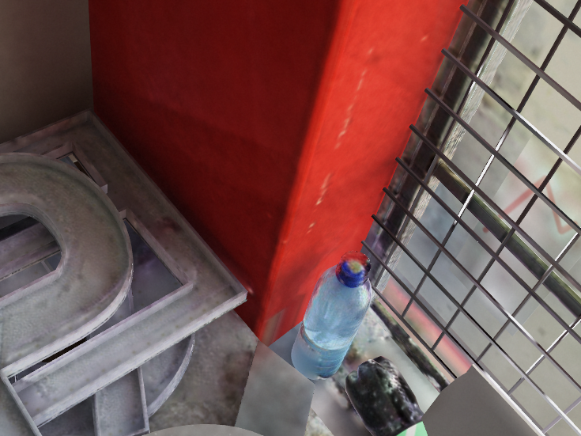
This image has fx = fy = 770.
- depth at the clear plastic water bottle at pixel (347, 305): 76.3 centimetres.
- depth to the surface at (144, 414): 73.1 centimetres.
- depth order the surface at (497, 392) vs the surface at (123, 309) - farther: The surface at (123, 309).
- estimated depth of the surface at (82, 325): 73.3 centimetres.
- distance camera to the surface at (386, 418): 82.7 centimetres.
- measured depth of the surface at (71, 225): 79.5 centimetres.
